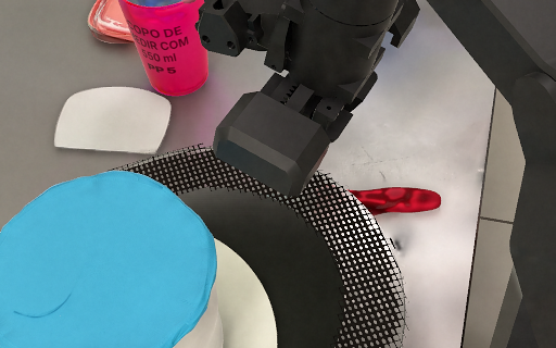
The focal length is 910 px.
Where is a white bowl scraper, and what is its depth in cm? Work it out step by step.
Position in the image: (91, 123)
Edge pixels: (58, 115), (169, 122)
Size in the image = sqrt((169 - 58)**2 + (122 - 115)**2) = 111 px
Physical size ~ 11.1 cm
Depth = focal length * physical size / size in the image = 910 * 11.1 / 111 = 91.0 cm
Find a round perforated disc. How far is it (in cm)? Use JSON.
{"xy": [403, 326], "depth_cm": 63.1}
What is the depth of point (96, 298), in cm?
53.5
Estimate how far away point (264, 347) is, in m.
0.618
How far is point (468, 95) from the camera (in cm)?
89.5
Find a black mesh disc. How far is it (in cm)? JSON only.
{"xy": [307, 282], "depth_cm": 65.5}
